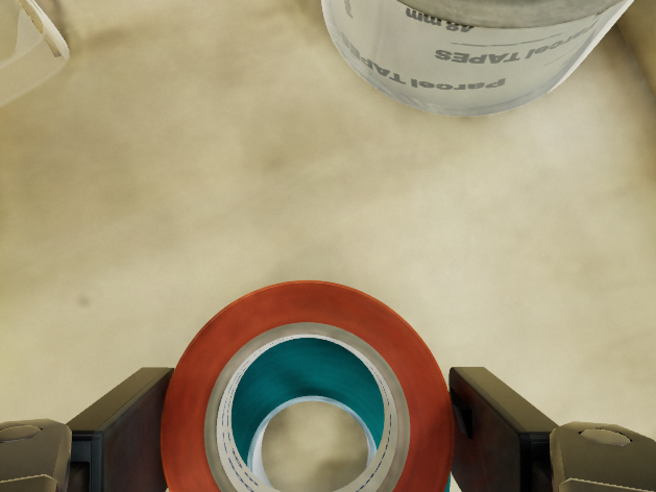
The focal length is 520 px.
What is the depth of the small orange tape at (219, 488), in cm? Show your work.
Actual size ≈ 5.2 cm
Opposite edges: (160, 435), (454, 435)
Apparent size = 454 - 160 = 294 px
Distance = focal length × actual size / apparent size = 520 × 5.2 / 294 = 9.2 cm
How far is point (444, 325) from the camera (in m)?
0.165
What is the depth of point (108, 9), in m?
0.191
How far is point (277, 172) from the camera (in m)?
0.176
